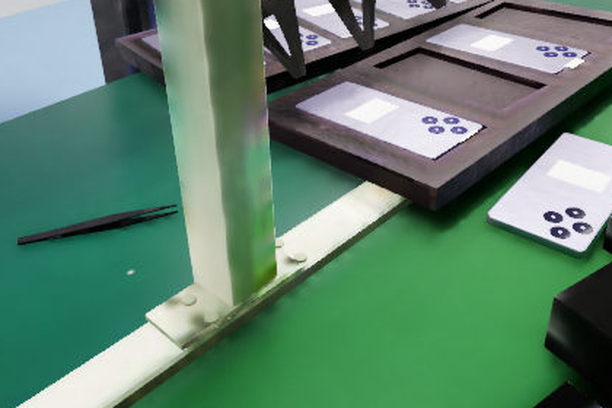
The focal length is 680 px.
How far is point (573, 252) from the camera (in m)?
0.479
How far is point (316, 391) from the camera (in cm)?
38.7
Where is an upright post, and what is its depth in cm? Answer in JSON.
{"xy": [213, 156], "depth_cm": 37.1}
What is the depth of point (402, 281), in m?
0.465
